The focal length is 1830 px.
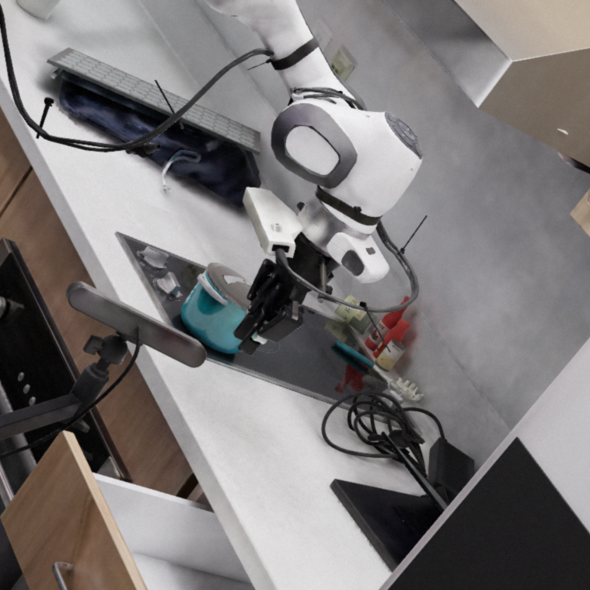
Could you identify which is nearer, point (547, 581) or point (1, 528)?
point (547, 581)

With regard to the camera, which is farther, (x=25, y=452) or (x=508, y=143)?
(x=508, y=143)

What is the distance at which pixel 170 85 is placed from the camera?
3.654 meters

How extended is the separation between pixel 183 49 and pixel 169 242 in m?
1.021

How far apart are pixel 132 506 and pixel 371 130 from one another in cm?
56.7

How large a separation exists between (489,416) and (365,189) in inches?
29.56

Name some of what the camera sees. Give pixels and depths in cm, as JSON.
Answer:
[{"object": "grey rectangular slab", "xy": [146, 93], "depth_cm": 328.1}, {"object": "blue pot", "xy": [215, 319], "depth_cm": 262.8}]

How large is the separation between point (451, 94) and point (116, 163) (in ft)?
1.954

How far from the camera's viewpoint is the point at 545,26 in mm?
2290

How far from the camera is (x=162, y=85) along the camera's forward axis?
361.8 cm

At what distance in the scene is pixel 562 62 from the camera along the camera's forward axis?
224.6 cm

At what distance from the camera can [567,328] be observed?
9.282ft

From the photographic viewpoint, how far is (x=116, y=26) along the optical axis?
3766 mm

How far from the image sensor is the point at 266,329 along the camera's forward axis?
2.306m

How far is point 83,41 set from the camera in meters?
3.541

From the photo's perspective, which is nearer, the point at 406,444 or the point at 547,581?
the point at 547,581

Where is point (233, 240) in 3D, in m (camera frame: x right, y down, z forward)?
(-0.104, -0.092, 3.120)

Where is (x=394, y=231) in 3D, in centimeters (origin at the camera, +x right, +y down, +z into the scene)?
(17.4, -11.1, 320.1)
